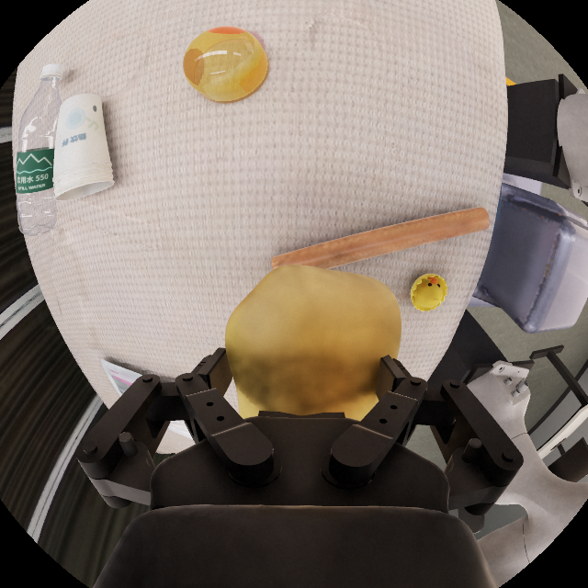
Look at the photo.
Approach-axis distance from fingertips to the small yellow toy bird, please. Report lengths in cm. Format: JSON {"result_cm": 10}
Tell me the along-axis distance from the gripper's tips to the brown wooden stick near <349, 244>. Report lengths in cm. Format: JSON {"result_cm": 9}
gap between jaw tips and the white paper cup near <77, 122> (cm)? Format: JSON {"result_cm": 30}
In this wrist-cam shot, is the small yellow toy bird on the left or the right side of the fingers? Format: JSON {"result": "right"}
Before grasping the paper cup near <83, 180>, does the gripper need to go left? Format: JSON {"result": true}
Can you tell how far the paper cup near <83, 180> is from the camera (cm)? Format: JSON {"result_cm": 15}
